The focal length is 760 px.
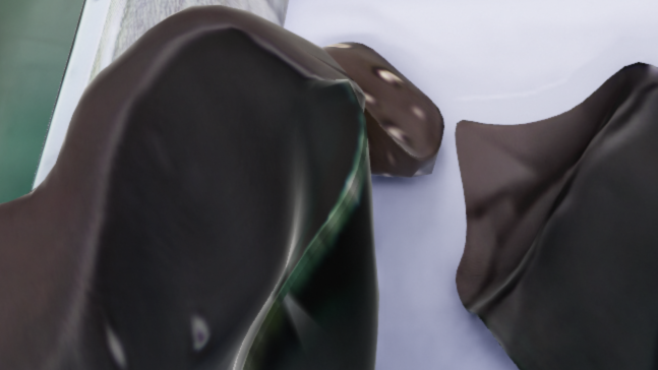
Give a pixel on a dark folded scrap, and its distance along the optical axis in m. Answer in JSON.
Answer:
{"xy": [606, 322], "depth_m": 0.284}

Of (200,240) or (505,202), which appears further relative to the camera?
(505,202)

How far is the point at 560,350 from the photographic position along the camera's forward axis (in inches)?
10.94

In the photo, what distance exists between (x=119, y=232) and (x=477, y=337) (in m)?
0.15

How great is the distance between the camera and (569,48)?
13.27 inches

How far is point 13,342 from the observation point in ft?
0.81

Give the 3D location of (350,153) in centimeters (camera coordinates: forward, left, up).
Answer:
(19.5, -0.6, 0.8)

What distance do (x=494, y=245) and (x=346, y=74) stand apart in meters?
0.12

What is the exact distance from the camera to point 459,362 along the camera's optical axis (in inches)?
12.22

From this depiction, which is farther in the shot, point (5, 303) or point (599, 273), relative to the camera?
point (599, 273)

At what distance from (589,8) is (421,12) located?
0.259ft

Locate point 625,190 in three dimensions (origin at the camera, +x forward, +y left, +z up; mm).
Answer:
(304, -121, -2)

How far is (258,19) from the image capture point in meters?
0.23

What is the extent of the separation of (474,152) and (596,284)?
0.263 feet

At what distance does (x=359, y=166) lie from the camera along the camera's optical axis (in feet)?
0.63

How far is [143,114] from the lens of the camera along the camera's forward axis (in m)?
0.23

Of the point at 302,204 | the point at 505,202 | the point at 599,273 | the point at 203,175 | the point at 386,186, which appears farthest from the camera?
the point at 386,186

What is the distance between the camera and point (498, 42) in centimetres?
34.9
